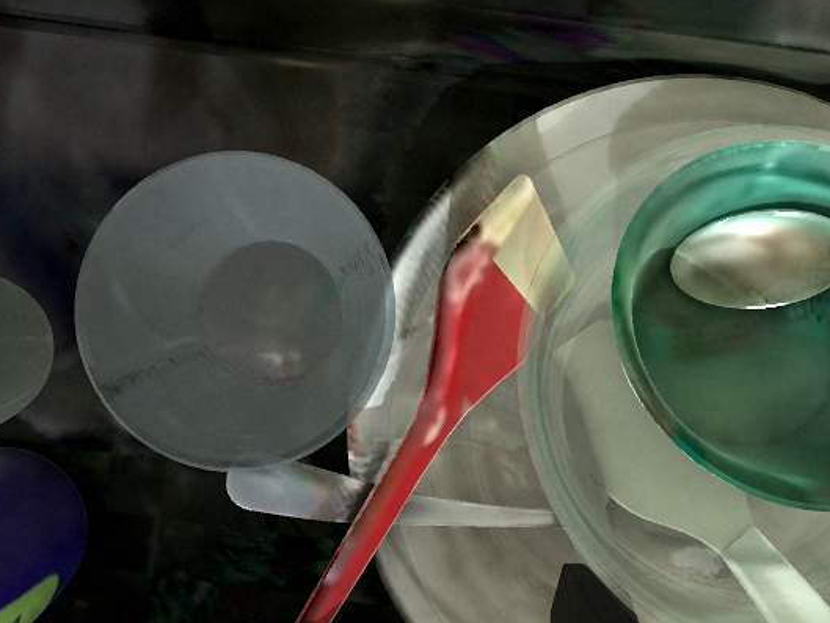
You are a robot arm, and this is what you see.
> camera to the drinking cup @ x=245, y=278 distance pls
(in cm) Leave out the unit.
31.9
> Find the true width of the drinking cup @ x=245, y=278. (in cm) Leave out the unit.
8.5
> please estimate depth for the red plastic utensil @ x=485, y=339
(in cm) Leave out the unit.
25.6
